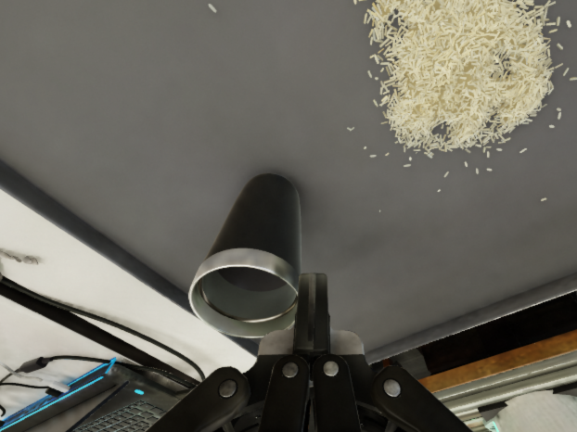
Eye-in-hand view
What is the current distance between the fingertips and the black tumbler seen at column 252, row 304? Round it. 12 centimeters.
